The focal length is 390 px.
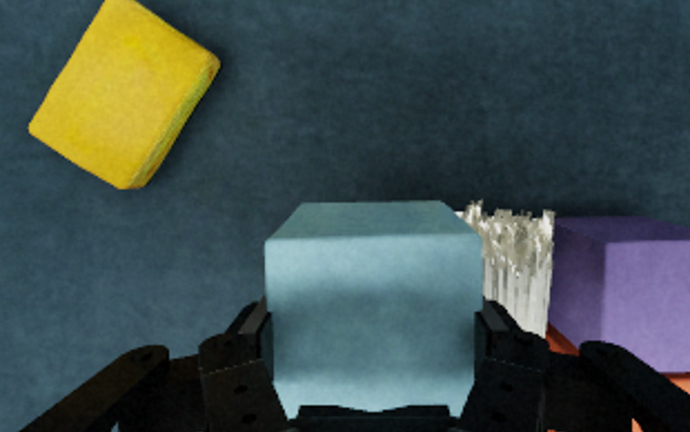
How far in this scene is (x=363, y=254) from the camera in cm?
12.3

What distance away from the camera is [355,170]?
0.860 feet

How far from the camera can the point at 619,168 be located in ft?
0.83

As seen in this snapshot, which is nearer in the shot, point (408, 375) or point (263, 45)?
point (408, 375)

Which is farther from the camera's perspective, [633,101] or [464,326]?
[633,101]

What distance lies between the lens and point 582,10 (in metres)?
0.23

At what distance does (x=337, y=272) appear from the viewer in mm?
125

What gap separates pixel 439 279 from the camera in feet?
0.40

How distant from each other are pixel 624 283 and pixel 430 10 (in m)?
0.20

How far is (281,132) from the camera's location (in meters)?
0.26

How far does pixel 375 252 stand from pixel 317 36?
183mm

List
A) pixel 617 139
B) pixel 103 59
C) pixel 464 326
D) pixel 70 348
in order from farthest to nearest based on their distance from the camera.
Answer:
pixel 70 348 > pixel 617 139 > pixel 103 59 > pixel 464 326

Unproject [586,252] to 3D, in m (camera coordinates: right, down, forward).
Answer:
(0.137, 0.019, 0.212)

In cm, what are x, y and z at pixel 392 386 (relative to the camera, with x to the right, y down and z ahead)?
(1.6, 5.3, 13.1)

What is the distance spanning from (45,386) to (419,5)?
0.37 metres

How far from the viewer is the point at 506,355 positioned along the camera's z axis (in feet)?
0.32

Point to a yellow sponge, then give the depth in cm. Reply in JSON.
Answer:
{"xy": [112, 132], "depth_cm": 23.3}

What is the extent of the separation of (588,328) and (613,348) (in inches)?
5.55
